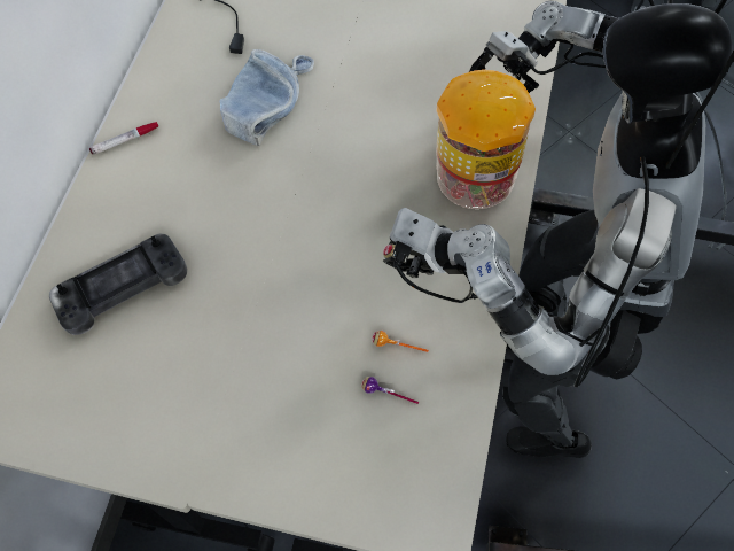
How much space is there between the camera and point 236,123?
4.604 ft

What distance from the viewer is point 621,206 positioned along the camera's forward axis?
1002 mm

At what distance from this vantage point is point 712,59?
860 millimetres

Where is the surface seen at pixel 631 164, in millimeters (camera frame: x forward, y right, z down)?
(1017, 347, -145)

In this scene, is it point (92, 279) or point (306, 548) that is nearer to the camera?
point (92, 279)

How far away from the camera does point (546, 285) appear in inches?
65.95

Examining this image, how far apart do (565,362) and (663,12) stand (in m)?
0.452

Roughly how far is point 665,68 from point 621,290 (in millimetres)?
256

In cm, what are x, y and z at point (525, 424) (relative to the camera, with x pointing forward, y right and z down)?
(171.7, 35.2, 32.9)

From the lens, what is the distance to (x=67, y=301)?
49.53 inches

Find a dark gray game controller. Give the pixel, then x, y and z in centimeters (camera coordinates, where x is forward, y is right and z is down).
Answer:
(102, 278), at (128.5, -43.8, 0.5)

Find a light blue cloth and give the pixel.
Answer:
[270,94]

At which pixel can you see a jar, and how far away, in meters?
(459, 162), 1.244 meters

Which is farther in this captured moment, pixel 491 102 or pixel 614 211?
pixel 491 102

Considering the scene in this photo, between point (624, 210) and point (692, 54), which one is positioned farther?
point (624, 210)

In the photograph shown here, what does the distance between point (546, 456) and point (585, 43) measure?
102.2 cm

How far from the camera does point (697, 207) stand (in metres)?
1.024

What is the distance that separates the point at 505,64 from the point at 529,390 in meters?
0.631

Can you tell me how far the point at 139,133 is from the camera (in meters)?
1.448

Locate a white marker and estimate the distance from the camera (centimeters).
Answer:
(118, 140), 143.9 centimeters

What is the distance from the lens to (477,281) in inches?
39.95
